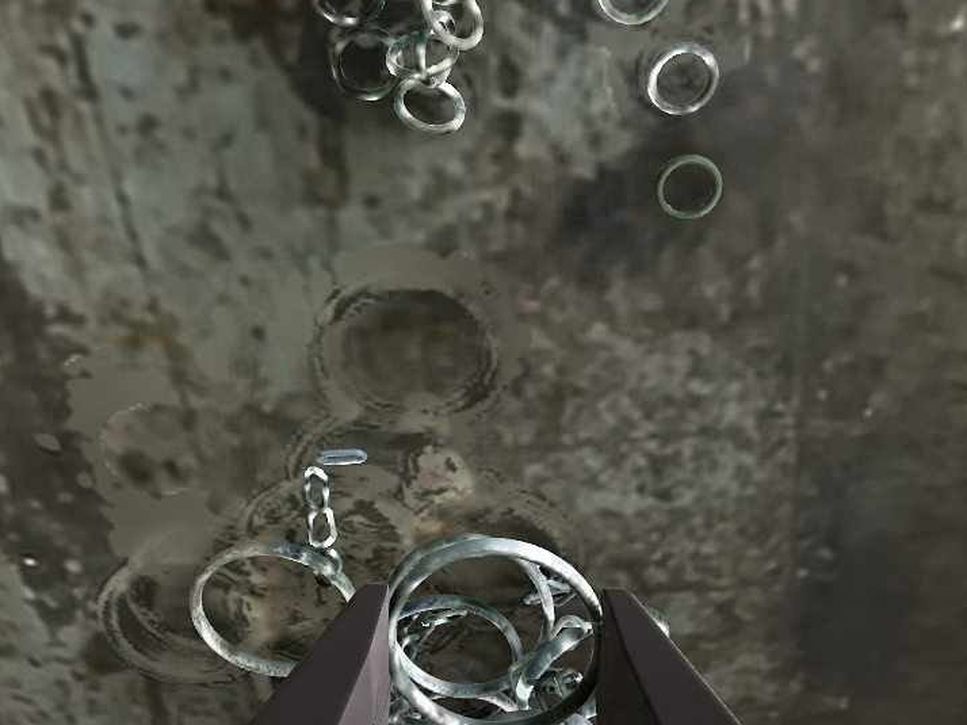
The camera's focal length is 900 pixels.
* **fingers to the silver ring at x=195, y=605 forward along the gripper's axis:** 2.7 centimetres.
* **the small grey-green ring at x=662, y=175 up/down from approach axis (gripper frame):** Up by 4.6 centimetres.
* **Own-frame vertical TCP shift toward the small silver ring at x=707, y=91:** Up.
* **the small grey-green ring at x=662, y=175 approach depth from the fingertips:** 2.8 centimetres.
* **fingertip plane to the small silver ring at x=707, y=91:** 2.8 centimetres.
* **L/R offset from the jaws to the small grey-green ring at x=662, y=175:** Right by 2.0 centimetres.
